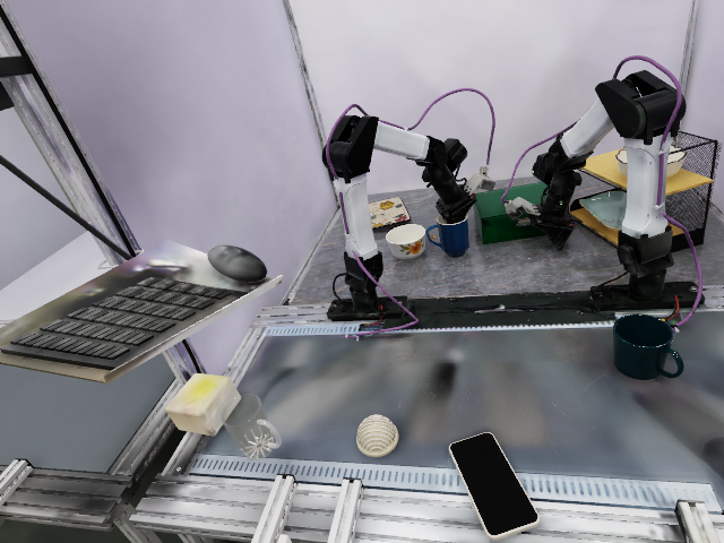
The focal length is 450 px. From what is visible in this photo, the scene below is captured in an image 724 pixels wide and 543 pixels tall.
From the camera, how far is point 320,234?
1660mm

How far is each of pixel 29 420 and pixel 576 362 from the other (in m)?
1.213

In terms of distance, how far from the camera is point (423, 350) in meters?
0.976

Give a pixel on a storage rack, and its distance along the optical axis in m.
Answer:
(673, 184), 1.018 m

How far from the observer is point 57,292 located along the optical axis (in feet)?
5.404

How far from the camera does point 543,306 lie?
40.03 inches

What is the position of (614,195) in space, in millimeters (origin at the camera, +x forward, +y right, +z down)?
(1300, 724, -219)

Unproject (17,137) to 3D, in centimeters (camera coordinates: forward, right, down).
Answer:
(193.4, -146.7, -57.1)

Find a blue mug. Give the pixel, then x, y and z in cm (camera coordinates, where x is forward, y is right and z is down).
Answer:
[459, 241], at (122.7, 26.4, -8.1)

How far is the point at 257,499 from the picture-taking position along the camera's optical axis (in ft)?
2.498

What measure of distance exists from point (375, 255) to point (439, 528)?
0.575 m

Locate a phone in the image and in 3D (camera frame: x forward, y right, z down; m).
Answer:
[491, 496], at (0.668, 0.190, 0.330)

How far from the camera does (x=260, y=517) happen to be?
2.299ft

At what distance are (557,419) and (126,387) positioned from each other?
0.953 metres

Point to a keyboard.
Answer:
(108, 344)

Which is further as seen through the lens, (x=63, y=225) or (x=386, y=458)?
(x=63, y=225)

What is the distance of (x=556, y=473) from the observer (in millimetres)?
687

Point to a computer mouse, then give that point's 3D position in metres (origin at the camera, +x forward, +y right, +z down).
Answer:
(222, 257), at (0.698, -0.215, -0.022)

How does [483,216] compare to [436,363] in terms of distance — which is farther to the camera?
[483,216]

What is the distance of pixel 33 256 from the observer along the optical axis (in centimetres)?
196.5

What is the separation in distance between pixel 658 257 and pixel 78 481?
1.221 meters

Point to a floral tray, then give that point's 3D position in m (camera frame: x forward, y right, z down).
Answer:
[391,212], at (1.597, 0.105, -0.209)

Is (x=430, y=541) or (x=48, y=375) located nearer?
(x=430, y=541)
